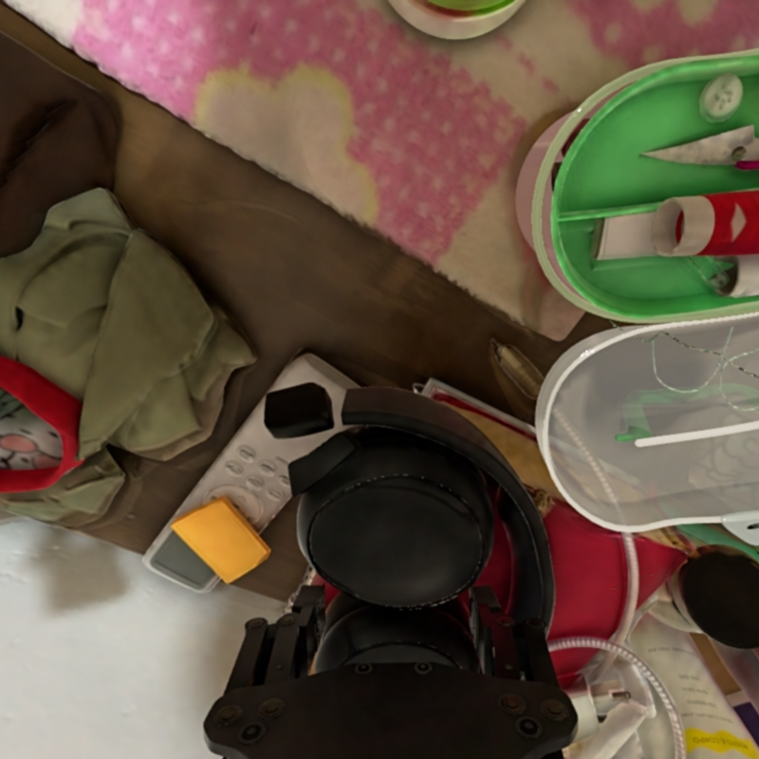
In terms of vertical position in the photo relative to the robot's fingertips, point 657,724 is further down.
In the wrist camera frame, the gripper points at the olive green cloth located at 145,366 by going up.
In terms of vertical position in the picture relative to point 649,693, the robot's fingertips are further up.
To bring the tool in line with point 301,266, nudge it left.
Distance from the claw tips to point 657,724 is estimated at 0.152 m.
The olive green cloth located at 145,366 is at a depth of 0.198 m.
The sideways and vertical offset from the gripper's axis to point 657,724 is 0.125 m right and 0.079 m down.
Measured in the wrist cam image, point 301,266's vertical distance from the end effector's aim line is 0.142 m up.
